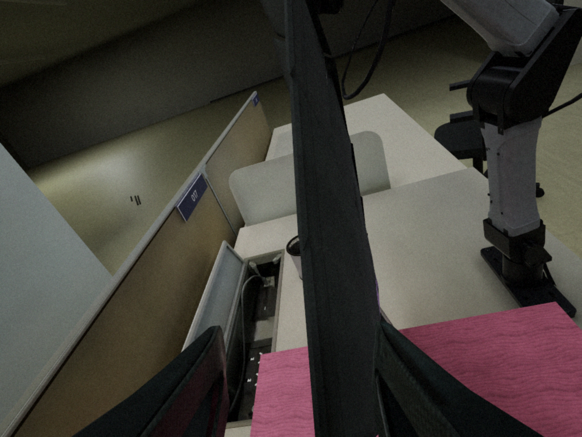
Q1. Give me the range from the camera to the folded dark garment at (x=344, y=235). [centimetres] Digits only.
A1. 18.8

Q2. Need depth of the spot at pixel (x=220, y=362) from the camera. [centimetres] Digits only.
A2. 8.5

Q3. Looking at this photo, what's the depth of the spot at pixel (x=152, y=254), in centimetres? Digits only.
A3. 72.5

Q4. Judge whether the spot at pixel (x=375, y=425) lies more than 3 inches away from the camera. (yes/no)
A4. yes

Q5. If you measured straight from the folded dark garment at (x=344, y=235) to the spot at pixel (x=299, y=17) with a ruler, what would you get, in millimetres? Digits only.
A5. 122

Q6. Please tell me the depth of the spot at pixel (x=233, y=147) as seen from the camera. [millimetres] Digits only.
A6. 1486

